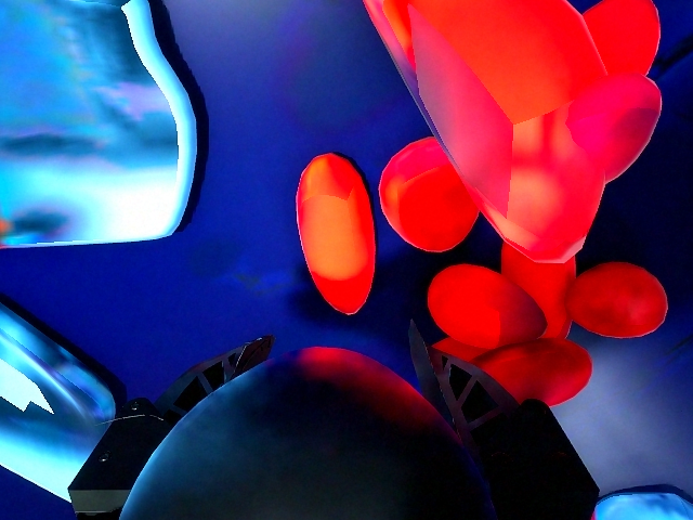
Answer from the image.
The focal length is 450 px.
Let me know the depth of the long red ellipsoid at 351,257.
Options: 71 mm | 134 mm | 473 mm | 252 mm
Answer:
252 mm
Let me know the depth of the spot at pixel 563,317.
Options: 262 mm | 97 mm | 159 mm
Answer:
262 mm
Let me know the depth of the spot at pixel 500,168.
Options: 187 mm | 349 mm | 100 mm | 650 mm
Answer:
187 mm
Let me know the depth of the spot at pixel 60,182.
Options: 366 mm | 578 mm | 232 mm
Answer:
232 mm
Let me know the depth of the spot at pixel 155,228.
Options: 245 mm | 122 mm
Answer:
245 mm
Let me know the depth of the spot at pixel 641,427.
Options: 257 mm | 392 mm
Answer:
392 mm
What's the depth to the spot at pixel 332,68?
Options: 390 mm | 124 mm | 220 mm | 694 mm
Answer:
220 mm
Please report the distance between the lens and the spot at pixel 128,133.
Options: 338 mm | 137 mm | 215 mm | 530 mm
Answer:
215 mm
